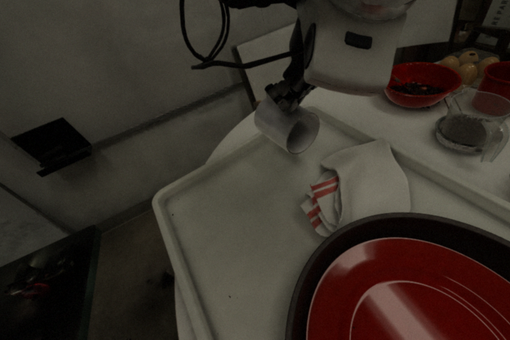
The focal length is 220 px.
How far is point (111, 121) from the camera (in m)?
1.01
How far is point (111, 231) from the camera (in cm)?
135.3
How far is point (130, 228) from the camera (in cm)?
134.0
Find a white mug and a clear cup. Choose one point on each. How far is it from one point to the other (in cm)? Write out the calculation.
White mug: at (300, 127), depth ≈ 44.1 cm
Clear cup: at (463, 115), depth ≈ 37.6 cm
Difference across the image ≈ 26.8 cm
Depth difference = 44.1 - 37.6 = 6.5 cm
Total distance = √(difference across the image² + depth difference²) = √(26.8² + 6.5²) = 27.6 cm
